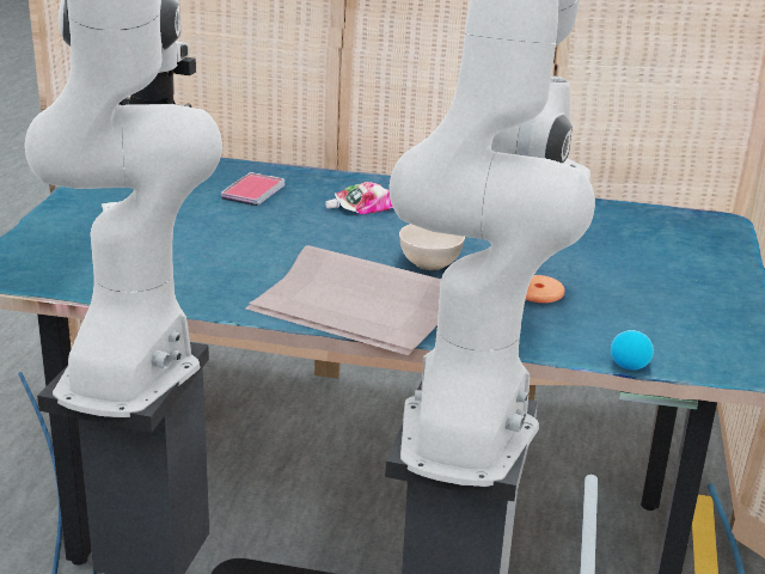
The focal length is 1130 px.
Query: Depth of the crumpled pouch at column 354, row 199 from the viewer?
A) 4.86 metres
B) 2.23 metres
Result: B)
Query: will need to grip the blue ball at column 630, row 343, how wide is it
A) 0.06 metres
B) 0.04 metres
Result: A)
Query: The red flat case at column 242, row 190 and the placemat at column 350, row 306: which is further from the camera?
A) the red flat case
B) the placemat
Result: A)
